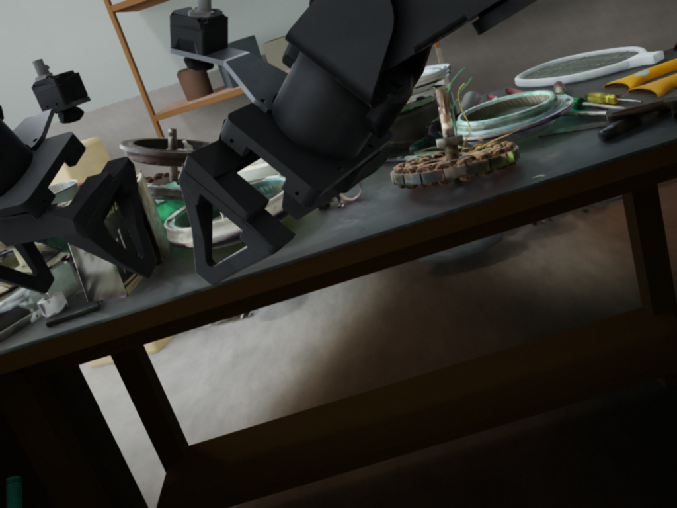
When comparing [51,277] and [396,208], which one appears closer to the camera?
[51,277]

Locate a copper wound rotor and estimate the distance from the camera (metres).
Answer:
(426, 168), 0.877 metres

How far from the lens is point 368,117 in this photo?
0.37m

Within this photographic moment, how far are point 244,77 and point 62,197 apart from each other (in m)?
0.95

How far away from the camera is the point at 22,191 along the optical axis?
420 mm

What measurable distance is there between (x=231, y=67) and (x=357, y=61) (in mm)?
95

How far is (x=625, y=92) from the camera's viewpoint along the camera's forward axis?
111.9 cm

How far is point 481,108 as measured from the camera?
1134 mm

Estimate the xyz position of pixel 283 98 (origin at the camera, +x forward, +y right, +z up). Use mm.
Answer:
(384, -30, 84)

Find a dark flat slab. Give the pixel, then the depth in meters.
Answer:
(75, 304), 0.940 meters

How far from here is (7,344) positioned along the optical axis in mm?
897

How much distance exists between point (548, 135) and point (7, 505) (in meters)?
1.04

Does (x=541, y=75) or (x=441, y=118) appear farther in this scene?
(x=541, y=75)

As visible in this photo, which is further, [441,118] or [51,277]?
[441,118]

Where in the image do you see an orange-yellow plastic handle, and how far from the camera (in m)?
[631,83], 1.129 m

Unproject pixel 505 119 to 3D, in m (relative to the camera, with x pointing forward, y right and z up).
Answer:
(1.009, 0.237, 0.191)

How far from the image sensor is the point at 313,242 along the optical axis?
2.956 feet

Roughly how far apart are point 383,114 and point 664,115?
0.71 meters

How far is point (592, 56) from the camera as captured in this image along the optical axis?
143.8cm

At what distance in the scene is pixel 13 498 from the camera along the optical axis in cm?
117.1
